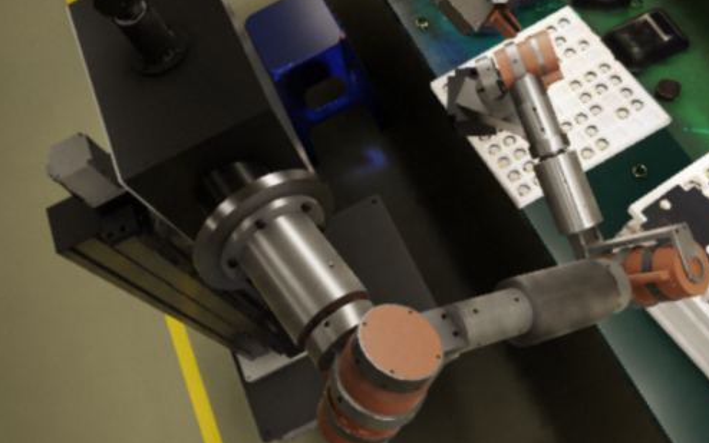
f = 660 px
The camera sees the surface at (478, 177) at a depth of 2.1m.
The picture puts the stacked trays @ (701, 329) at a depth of 1.0m.
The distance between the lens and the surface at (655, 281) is 0.7m.
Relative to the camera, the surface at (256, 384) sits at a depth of 1.6m.
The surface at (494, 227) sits 2.1m from the camera.
